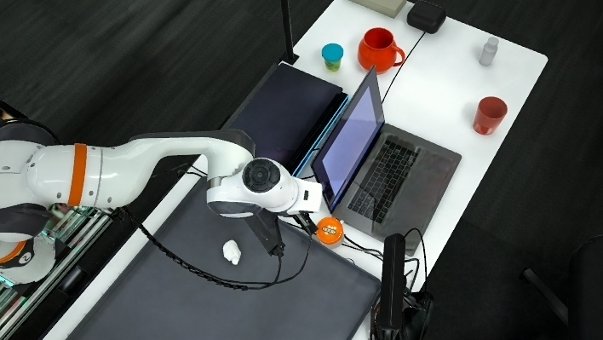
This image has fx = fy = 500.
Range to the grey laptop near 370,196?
1.44 m
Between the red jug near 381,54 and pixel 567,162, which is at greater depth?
pixel 567,162
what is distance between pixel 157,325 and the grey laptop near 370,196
0.68 m
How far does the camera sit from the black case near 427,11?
1.71 m
